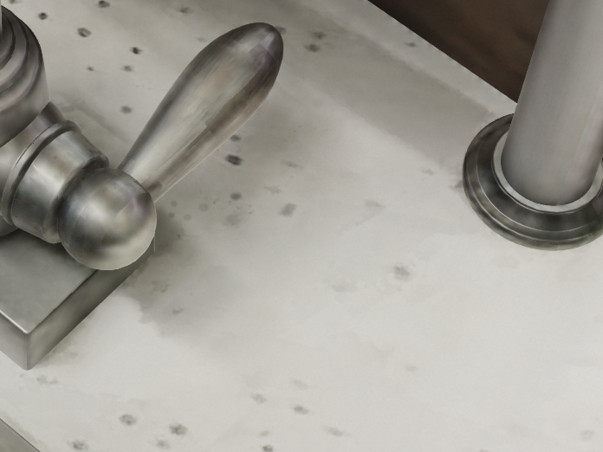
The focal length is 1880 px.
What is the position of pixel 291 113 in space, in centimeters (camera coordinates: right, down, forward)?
(-0.3, -3.3, 54.2)

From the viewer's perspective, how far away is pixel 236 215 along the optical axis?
0.52 meters

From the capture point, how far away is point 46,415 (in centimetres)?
48.2

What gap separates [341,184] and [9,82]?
117mm

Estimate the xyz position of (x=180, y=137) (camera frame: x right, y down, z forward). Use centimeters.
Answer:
(-3.0, -2.2, 46.7)

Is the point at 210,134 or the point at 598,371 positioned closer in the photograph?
the point at 210,134

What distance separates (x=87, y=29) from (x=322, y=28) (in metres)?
0.07

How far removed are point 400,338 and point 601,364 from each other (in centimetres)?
5.5

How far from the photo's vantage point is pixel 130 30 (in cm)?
55.3

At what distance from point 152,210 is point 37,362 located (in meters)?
0.06

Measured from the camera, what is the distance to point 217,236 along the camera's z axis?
517 mm

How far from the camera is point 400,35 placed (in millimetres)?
561

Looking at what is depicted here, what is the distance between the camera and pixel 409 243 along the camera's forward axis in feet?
1.71

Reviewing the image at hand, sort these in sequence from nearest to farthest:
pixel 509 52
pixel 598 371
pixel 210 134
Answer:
pixel 210 134, pixel 598 371, pixel 509 52

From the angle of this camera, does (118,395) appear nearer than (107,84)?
Yes

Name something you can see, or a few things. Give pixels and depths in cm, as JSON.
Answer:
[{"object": "tap lever", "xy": [204, 107], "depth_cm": 46.9}]

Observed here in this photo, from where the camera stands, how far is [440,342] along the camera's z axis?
50.5cm

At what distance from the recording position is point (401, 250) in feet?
1.71
